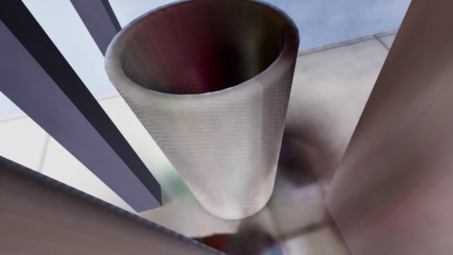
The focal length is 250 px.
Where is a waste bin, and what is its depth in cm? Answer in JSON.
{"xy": [184, 71], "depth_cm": 30.1}
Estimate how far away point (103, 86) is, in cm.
55.3
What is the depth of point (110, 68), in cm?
19.6
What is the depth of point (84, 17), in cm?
37.4
